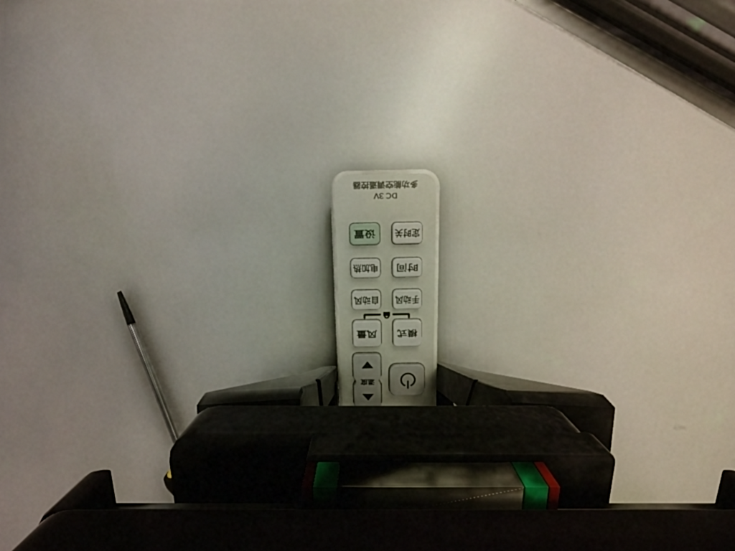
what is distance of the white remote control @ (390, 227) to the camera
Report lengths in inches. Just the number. 4
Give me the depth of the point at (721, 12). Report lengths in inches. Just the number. 5
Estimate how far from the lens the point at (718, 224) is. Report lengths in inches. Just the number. 5
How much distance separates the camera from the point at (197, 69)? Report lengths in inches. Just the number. 5
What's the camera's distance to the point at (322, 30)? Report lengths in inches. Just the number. 5
